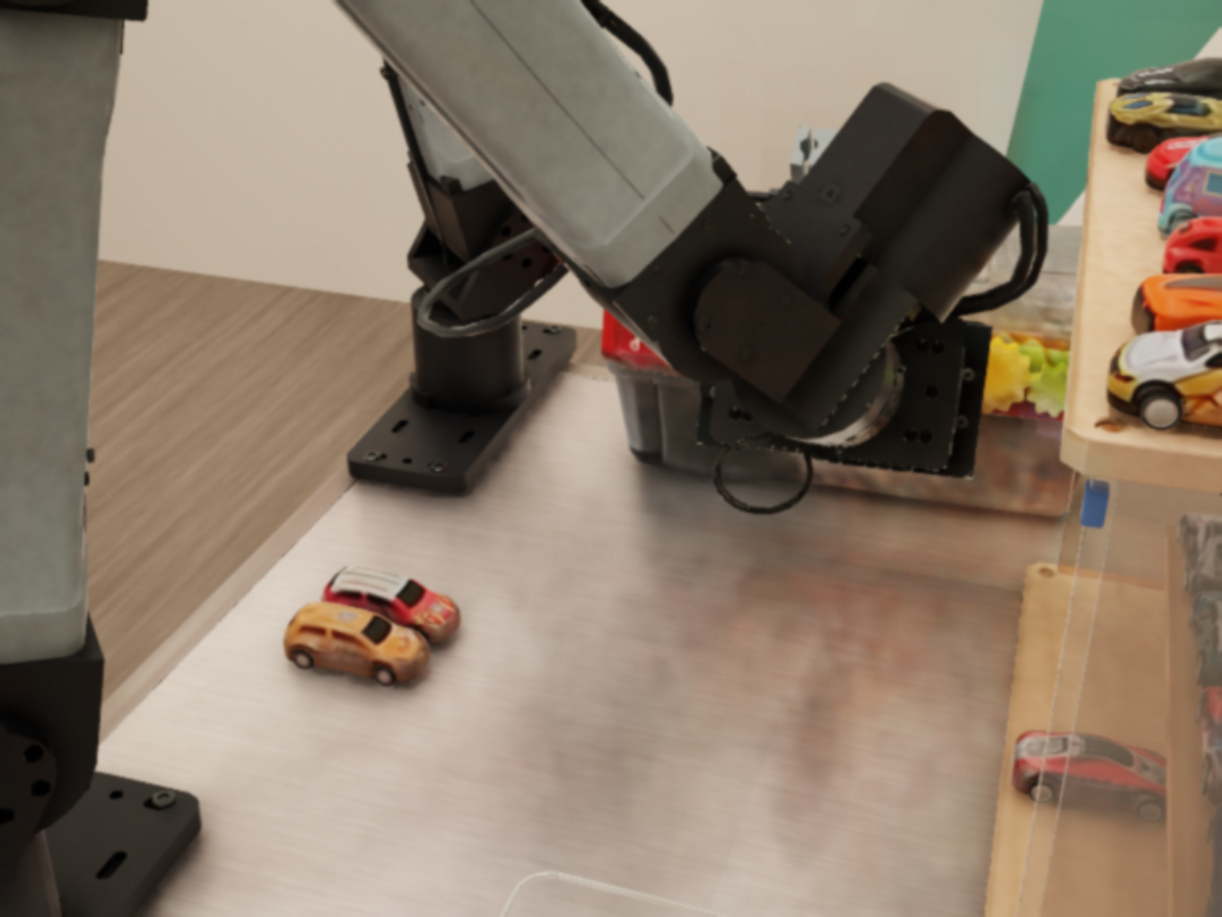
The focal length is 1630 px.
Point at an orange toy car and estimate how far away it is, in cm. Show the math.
Position in the image: (355, 634)
Edges: (284, 629), (429, 658)
Size in the image = √((429 − 284)² + (658 − 629)²) = 148 px
True size ≈ 6.6 cm
Depth = focal length × true size / size in the image = 1630 × 6.6 / 148 = 72.7 cm
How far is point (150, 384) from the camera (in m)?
2.512
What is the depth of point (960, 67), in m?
2.318
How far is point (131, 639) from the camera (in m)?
1.927
